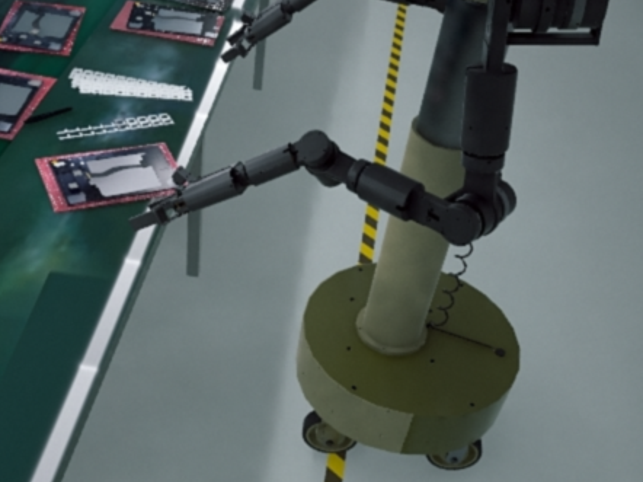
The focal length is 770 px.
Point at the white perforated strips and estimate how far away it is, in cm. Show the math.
Position in the image: (111, 91)
Endpoints: (80, 88), (193, 96)
Size in the image = √((193 − 80)² + (96 − 88)²) = 113 px
True size ≈ 27.5 cm
Depth = focal length × true size ÷ size in the image = 770 × 27.5 ÷ 113 = 187.4 cm
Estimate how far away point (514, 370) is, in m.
2.01
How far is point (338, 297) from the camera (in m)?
2.11
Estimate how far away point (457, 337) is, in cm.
206.8
